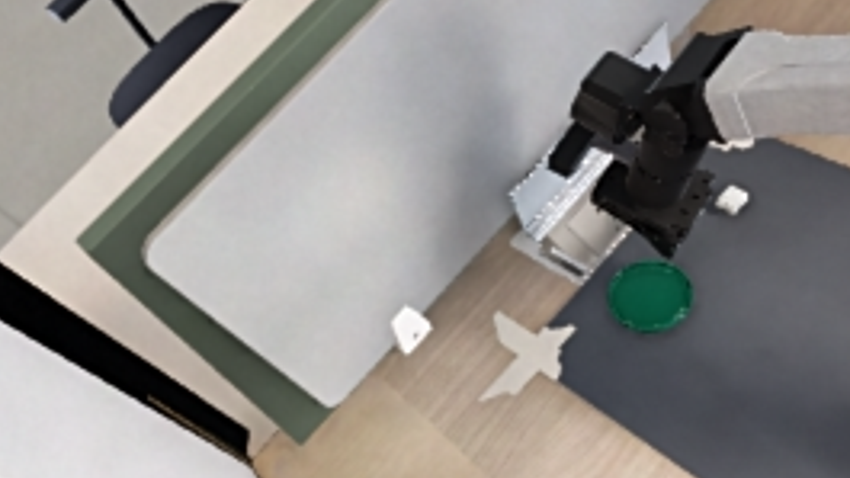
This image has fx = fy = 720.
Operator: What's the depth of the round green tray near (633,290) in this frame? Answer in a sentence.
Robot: The round green tray near (633,290) lies at roughly 84.4 centimetres from the camera.
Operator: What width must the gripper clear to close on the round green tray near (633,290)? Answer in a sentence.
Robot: The breadth of the round green tray near (633,290) is about 9.2 centimetres.
